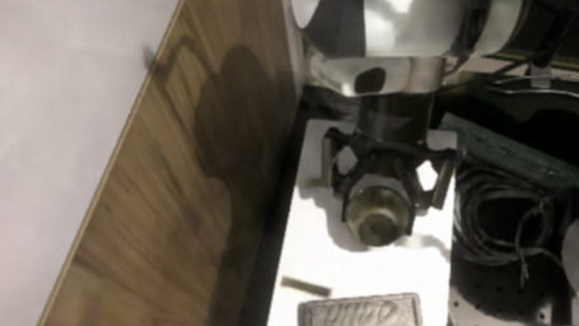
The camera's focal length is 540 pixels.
Q1. Is it more than 10 inches from the camera to the grey cable coil at (490, 251)?
A: No
B: Yes
A1. B

Q2. Estimate how far from the lens the metallic cup at (384, 224) is.
A: 5.3 inches
B: 11.6 inches
C: 25.4 inches
A2. C

Q3. distance from camera to the spot at (171, 96)?
A: 51.9 inches
B: 29.6 inches
C: 91.1 inches
A3. B

Q4. In terms of distance from the camera, by what margin does the spot at (160, 301) exceed the spot at (4, 181)?
A: 7.0 inches
B: 15.5 inches
C: 10.4 inches
D: 4.7 inches
A4. B

Q5. Which one is farther, camera-wise: the spot at (4, 56) or the spot at (90, 307)?
A: the spot at (4, 56)
B: the spot at (90, 307)
A5. B

Q6. Quick check: how far is the grey cable coil at (490, 251) from the metallic cup at (384, 224)?
A: 5.2 inches
B: 9.1 inches
A6. A

